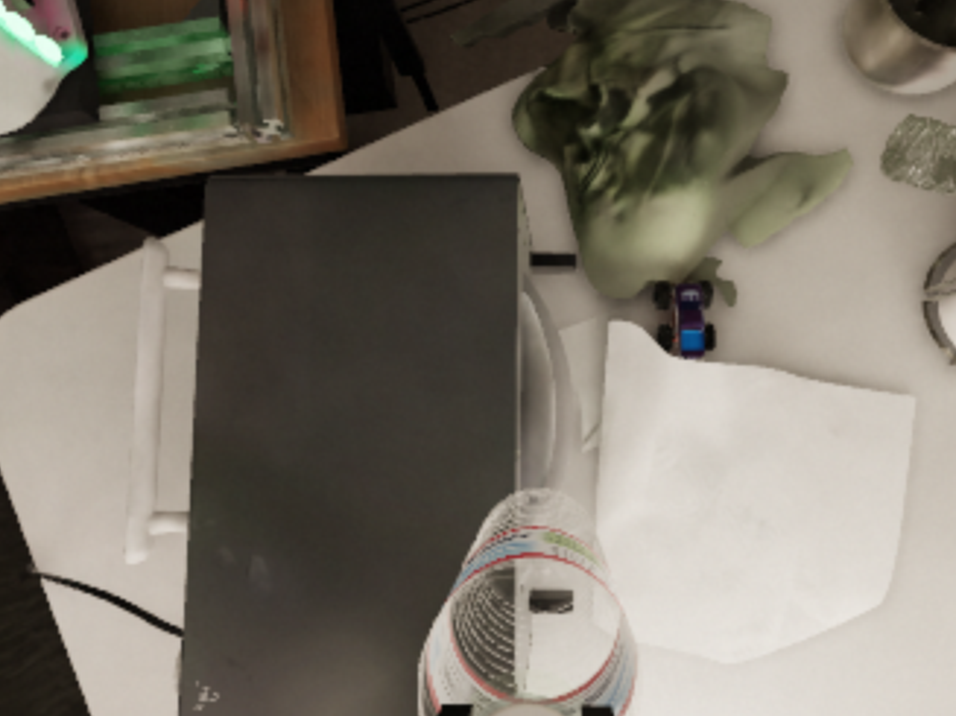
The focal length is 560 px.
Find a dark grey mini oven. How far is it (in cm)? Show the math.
Position in the image: (320, 296)
Endpoints: (128, 458), (566, 465)
Span in the image = √((566 - 128)² + (465 - 458)²) = 438 px
Actual span ≈ 27.4 cm
Depth = focal length · actual span / span in the image = 560 · 27.4 / 438 = 35.0 cm
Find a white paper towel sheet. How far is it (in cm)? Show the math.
Position in the image: (688, 504)
Endpoints: (599, 469), (897, 543)
Span in the image = √((897 - 599)² + (543 - 469)²) = 307 px
Actual span ≈ 28.7 cm
Depth = focal length · actual span / span in the image = 560 · 28.7 / 307 = 52.4 cm
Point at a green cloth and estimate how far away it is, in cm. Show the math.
Position in the image: (685, 86)
Endpoints: (564, 183), (768, 67)
Span in the image = √((768 - 564)² + (183 - 67)²) = 235 px
Actual span ≈ 22.9 cm
Depth = focal length · actual span / span in the image = 560 · 22.9 / 235 = 54.6 cm
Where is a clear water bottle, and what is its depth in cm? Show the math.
Position in the image: (495, 623)
Endpoints: (441, 610), (627, 624)
Span in the image = √((627 - 441)² + (624 - 610)²) = 187 px
Actual span ≈ 5.1 cm
Depth = focal length · actual span / span in the image = 560 · 5.1 / 187 = 15.3 cm
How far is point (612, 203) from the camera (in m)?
0.525
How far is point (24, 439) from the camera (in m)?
0.556
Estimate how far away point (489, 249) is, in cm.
34.8
